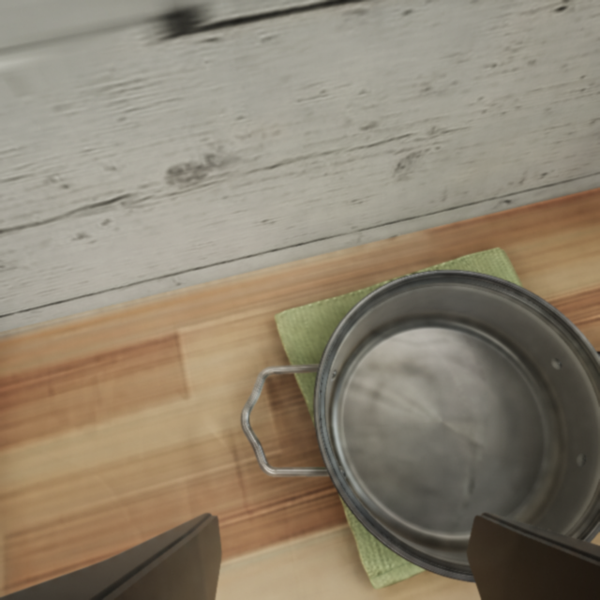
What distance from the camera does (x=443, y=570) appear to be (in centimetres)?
13.7

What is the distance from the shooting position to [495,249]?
0.702 feet

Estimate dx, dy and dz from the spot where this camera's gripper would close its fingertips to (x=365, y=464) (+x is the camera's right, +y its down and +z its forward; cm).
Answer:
(1.5, 1.5, 8.4)

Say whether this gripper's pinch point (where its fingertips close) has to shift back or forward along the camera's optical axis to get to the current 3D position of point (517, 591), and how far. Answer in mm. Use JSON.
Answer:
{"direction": "back", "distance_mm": 19}

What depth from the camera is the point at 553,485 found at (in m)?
0.171

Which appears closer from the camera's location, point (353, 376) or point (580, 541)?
point (580, 541)

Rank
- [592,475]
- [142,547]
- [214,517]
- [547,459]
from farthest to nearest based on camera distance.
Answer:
[547,459]
[592,475]
[214,517]
[142,547]

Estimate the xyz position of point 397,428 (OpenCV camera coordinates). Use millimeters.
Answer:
(36, 48, 182)

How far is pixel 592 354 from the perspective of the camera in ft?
0.532

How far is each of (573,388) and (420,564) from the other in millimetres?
84

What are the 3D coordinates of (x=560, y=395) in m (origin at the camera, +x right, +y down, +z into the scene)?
(0.096, 0.035, 0.180)

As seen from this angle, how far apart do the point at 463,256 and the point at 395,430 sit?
0.274ft

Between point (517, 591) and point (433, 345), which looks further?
point (433, 345)

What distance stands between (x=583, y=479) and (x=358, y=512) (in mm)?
77

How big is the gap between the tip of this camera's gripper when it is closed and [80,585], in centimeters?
5.8

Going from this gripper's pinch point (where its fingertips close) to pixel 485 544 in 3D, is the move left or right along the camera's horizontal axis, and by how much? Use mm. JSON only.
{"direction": "right", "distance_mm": 24}

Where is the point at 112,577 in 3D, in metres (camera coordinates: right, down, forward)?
(-0.019, 0.028, 0.048)

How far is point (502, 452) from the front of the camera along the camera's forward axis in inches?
7.01

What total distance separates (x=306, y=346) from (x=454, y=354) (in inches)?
2.33

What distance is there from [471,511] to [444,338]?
0.210 ft

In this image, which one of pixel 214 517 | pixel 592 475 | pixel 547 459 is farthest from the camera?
pixel 547 459

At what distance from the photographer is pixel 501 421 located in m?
0.183

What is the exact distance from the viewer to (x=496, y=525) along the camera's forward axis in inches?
3.17

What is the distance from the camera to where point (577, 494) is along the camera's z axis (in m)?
0.156

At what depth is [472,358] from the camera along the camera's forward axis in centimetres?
19.3

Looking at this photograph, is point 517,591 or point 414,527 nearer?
point 517,591
